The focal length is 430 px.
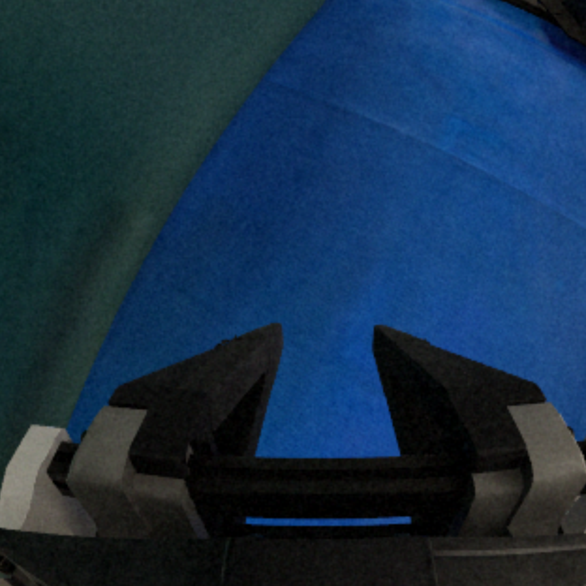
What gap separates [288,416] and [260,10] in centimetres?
45.8

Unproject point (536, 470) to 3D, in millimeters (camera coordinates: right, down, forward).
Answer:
(46, 34, 66)

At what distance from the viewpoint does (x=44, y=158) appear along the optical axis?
0.28 meters

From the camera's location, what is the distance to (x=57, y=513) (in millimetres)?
82

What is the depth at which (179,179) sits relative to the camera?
445 mm

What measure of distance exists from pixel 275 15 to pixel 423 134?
0.24 meters

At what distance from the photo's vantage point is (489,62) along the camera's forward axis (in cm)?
47.3

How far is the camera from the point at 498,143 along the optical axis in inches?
17.49

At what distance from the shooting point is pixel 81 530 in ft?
0.30

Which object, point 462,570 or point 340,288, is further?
point 340,288

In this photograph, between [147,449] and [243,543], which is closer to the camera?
[243,543]

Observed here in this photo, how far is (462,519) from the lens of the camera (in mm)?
75

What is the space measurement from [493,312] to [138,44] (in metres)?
0.42

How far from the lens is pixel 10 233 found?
282 mm

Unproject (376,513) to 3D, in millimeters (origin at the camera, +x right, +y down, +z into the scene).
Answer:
(17, 46, 79)

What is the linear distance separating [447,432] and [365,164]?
15.96 inches

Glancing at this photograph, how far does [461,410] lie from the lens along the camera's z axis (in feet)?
0.27

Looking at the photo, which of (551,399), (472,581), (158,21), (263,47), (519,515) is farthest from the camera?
(263,47)

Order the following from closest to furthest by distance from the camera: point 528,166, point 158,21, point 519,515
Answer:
point 519,515
point 158,21
point 528,166

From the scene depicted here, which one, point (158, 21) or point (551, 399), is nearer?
point (158, 21)

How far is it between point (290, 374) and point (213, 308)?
103 mm

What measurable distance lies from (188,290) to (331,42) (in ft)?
1.21

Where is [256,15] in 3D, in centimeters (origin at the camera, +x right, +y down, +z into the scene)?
(-5.1, -32.8, 43.1)
